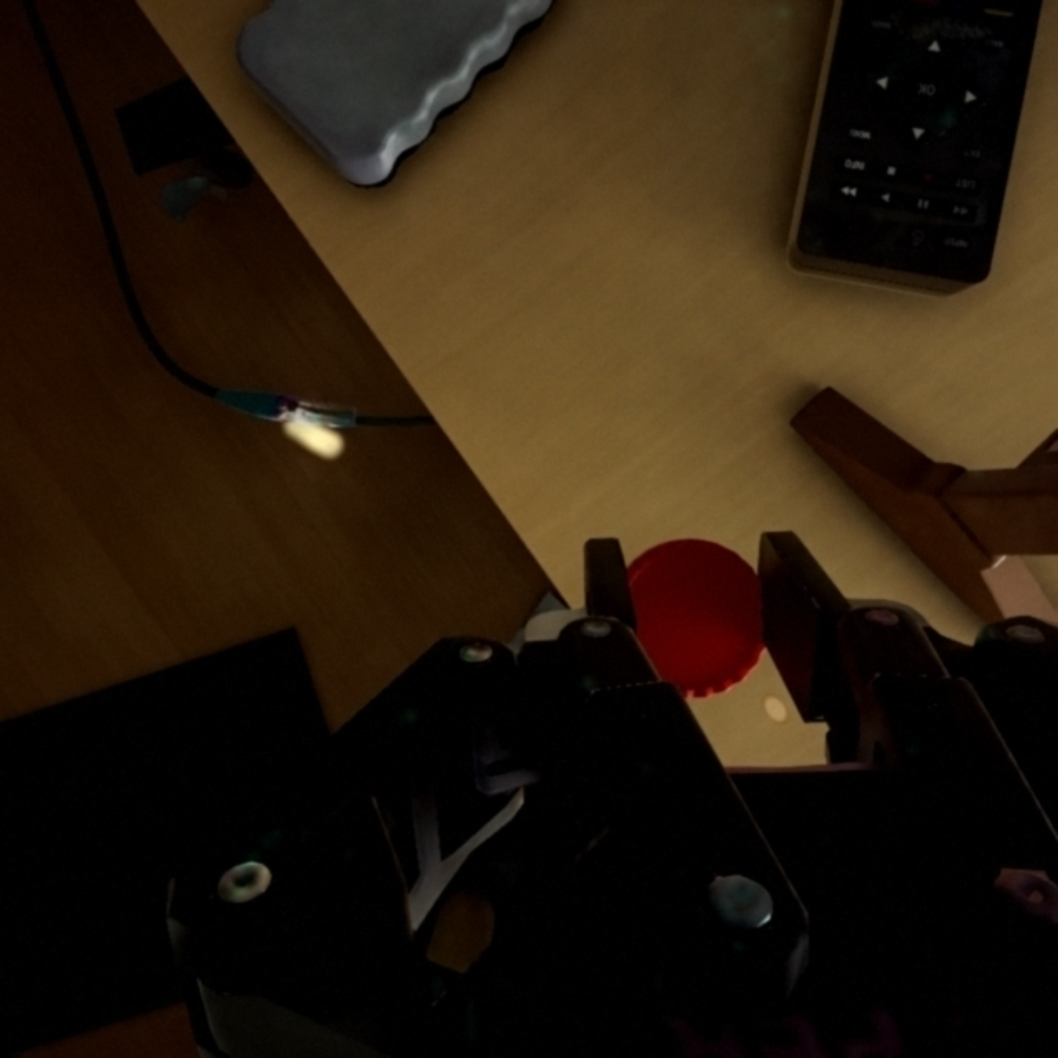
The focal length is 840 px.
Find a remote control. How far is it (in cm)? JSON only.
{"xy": [878, 200], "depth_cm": 23.2}
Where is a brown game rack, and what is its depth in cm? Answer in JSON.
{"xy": [966, 553], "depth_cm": 23.2}
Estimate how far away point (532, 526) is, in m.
0.263
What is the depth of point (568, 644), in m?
0.124
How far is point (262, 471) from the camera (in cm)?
101.9
